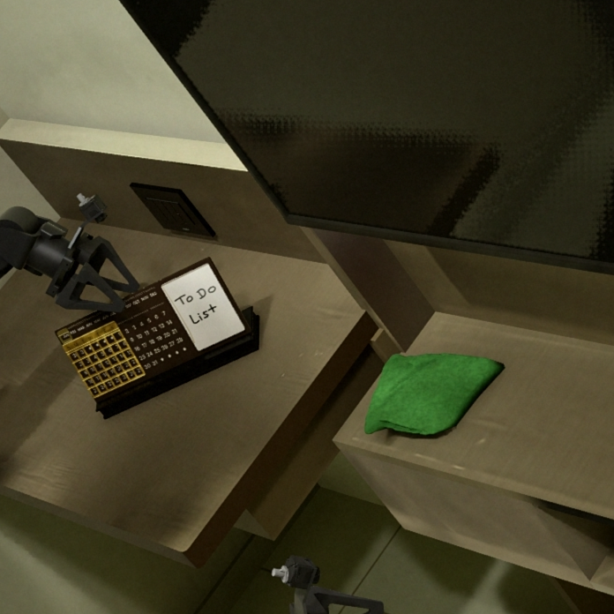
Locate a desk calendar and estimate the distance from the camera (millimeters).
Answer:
(192, 330), 2663 millimeters

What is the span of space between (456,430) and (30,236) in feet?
2.06

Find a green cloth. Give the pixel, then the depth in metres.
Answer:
(397,399), 2.502 metres

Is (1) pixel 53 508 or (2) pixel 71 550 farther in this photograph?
(2) pixel 71 550

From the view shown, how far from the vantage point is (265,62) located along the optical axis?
2.10 metres

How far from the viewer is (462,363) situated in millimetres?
2499

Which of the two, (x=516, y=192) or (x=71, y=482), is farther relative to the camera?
(x=71, y=482)

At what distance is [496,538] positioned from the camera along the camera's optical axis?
2495mm

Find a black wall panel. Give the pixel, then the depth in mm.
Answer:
(168, 194), 2829 mm

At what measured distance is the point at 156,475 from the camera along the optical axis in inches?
101.63

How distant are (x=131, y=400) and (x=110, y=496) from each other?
0.16m

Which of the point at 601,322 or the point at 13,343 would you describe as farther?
the point at 13,343

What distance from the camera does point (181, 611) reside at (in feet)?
11.40

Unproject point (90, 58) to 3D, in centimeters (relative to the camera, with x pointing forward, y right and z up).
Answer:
(274.9, -30.2, 34.6)

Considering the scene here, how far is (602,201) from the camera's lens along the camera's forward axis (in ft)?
6.25

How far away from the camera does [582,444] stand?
2322mm

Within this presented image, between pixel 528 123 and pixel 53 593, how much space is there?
168.2 cm

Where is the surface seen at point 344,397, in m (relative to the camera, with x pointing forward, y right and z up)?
(2.638, 0.050, -0.121)

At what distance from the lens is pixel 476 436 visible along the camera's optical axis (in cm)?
243.1

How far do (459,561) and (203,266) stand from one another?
924 mm
